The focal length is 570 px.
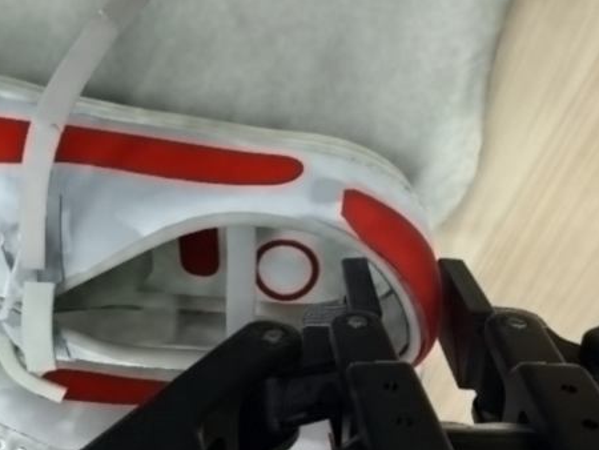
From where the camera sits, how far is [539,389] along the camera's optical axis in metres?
0.095

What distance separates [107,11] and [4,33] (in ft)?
0.260

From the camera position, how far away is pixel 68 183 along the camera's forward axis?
15.4 cm

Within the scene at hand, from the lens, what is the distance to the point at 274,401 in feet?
0.380

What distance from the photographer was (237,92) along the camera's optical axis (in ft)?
0.717

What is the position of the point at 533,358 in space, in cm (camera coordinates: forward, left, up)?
(11.0, -4.5, -2.6)

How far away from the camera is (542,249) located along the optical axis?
0.247 metres

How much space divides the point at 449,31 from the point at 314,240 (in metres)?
0.090

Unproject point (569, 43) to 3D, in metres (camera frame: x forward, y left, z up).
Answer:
(0.220, -0.099, 0.065)

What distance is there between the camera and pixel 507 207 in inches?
9.46

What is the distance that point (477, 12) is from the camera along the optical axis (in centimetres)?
21.2

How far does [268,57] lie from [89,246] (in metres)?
0.104

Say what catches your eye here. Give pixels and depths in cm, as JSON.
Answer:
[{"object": "white red shoe", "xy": [37, 195], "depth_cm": 13.9}]

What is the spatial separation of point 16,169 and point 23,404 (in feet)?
0.317

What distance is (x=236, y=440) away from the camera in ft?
0.341
